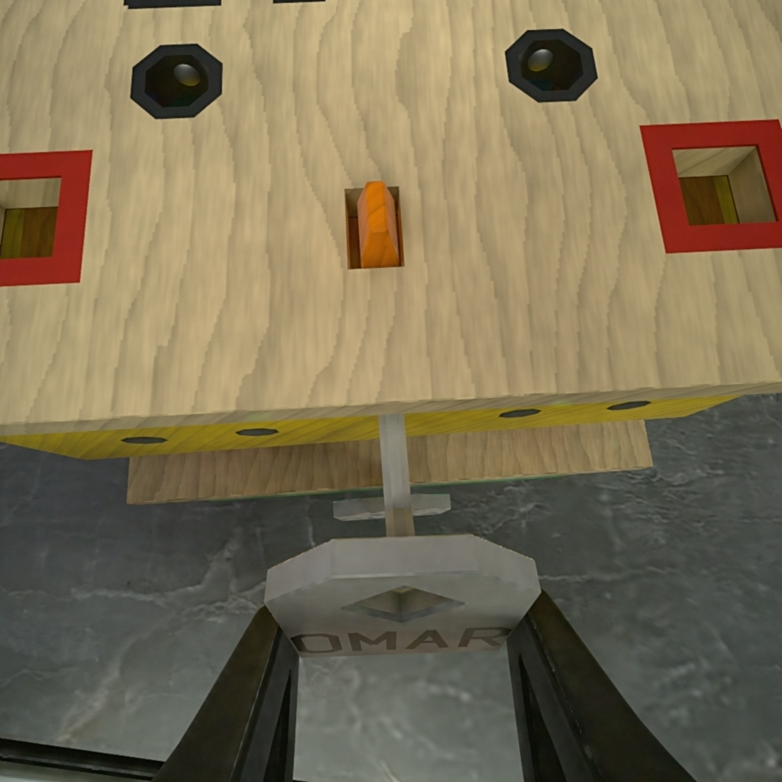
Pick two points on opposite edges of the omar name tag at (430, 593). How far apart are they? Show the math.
Actual size ≈ 3.7 cm
Edges: (264, 600), (540, 589)
Size in pixels = √((540 − 264)² + (600 − 589)²) = 276 px
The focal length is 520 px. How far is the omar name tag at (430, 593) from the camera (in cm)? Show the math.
Depth = focal length × actual size / size in pixels = 520 × 3.7 / 276 = 7.0 cm
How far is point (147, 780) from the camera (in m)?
0.236
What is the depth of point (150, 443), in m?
0.106
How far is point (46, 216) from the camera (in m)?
0.105
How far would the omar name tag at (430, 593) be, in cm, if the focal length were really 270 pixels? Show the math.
Depth = focal length × actual size / size in pixels = 270 × 3.7 / 276 = 3.6 cm
